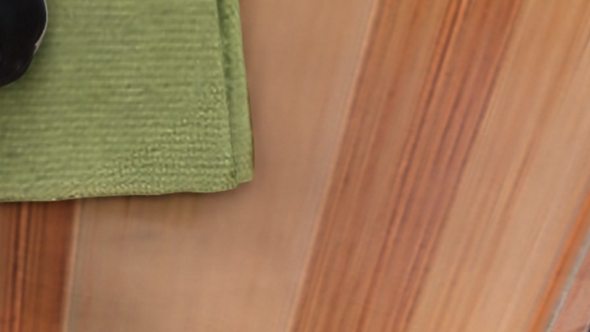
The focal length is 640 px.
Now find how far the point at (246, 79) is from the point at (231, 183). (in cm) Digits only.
2.4
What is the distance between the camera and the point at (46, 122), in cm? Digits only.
14.1
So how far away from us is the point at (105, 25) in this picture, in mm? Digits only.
133
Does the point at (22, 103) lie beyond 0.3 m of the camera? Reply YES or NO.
NO
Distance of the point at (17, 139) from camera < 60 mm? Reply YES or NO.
NO
